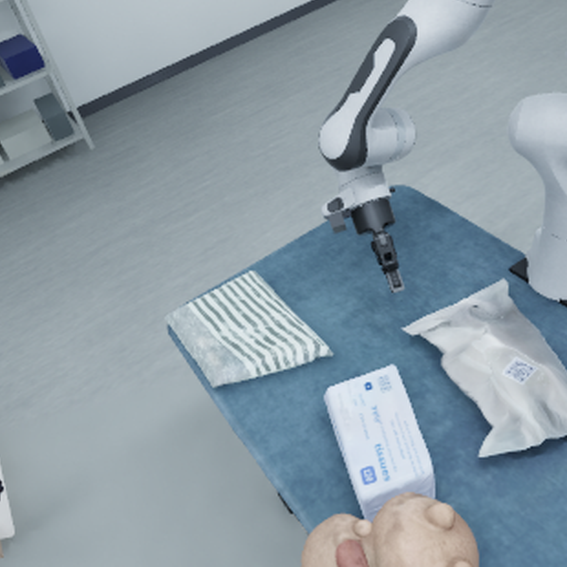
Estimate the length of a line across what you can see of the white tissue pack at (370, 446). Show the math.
Physical span ≈ 12.4 cm
Edges: (344, 456), (418, 430)
Span in the image = √((418 - 344)² + (456 - 430)²) = 78 px
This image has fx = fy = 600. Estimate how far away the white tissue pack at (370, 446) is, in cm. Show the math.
Distance from the camera = focal length × physical span / span in the image = 600 × 12.4 / 78 = 95.4 cm
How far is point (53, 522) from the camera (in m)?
1.884
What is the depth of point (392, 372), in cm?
101.8
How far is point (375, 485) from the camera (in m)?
0.879
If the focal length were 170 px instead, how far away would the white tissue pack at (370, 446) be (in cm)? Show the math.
Distance from the camera = focal length × physical span / span in the image = 170 × 12.4 / 78 = 27.0 cm
